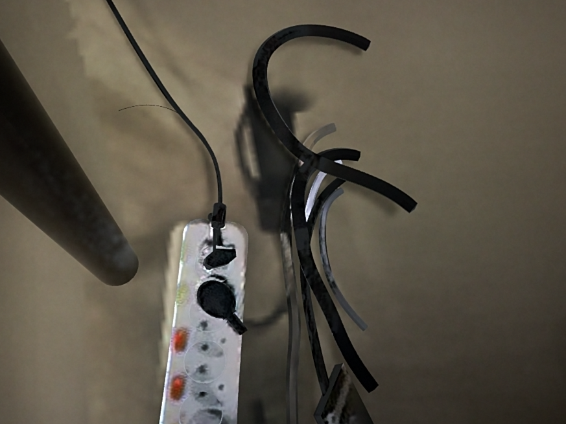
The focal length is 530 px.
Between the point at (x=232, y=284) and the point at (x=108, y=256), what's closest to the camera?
the point at (x=108, y=256)
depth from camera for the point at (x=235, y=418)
46.9cm
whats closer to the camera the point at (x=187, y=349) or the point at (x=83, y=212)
the point at (x=83, y=212)
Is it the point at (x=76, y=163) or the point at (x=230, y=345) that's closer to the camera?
the point at (x=76, y=163)
